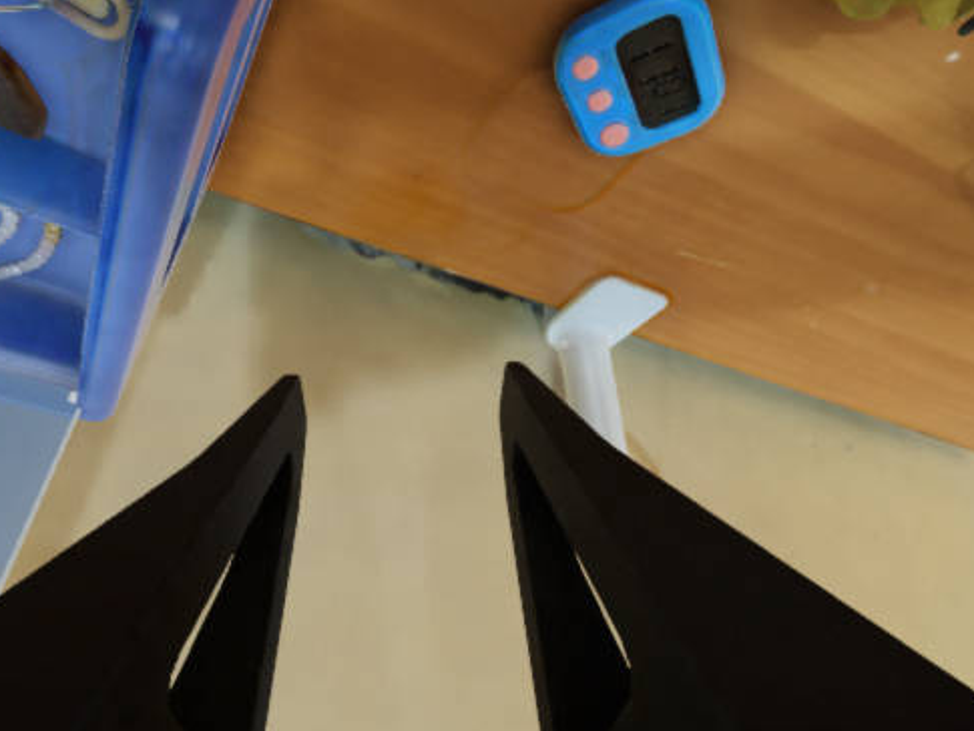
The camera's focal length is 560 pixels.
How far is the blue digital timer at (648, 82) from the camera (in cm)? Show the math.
Real size: about 6.9 cm
Edges: (611, 0), (674, 138)
Size in pixels = sqrt((674 - 611)^2 + (138 - 0)^2) = 152 px
Depth = focal length * real size / size in pixels = 560 * 6.9 / 152 = 25.4 cm
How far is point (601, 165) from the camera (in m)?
0.29
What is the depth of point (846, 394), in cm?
45.8
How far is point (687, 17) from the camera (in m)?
0.21
